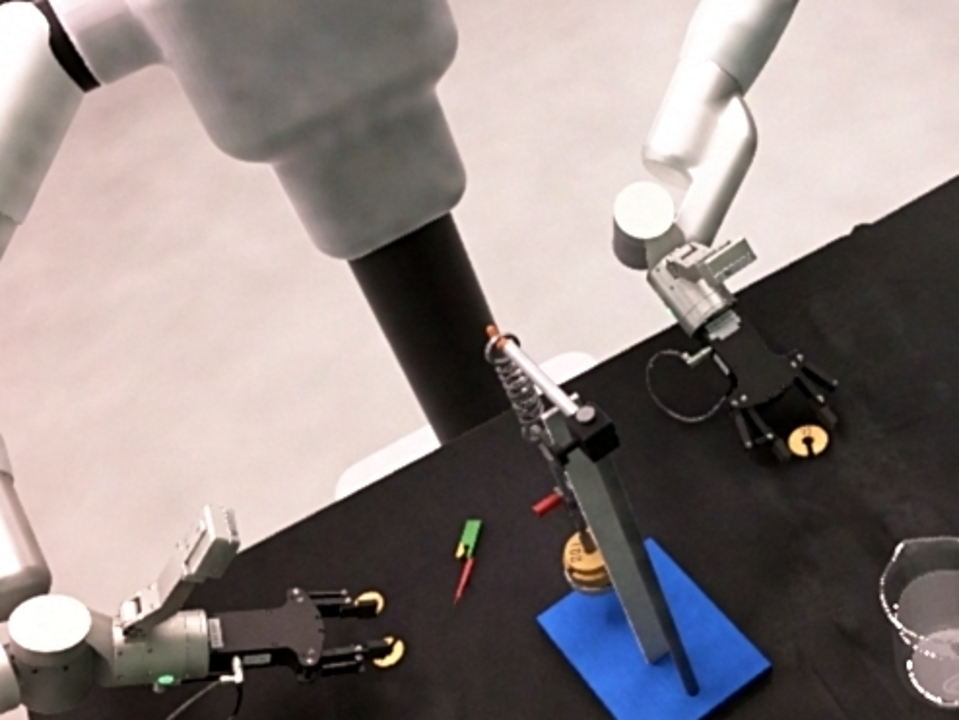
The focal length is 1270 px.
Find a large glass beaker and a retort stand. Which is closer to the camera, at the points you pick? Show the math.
Large glass beaker: pixel (938, 589), depth ≈ 98.3 cm
Retort stand: pixel (629, 647), depth ≈ 109.3 cm
Comparison: 98.3 < 109.3
Closer to the camera: large glass beaker
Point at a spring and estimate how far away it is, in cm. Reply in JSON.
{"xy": [513, 387], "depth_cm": 90.9}
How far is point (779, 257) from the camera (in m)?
2.504
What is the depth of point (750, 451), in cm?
121.9
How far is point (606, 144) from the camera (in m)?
2.866
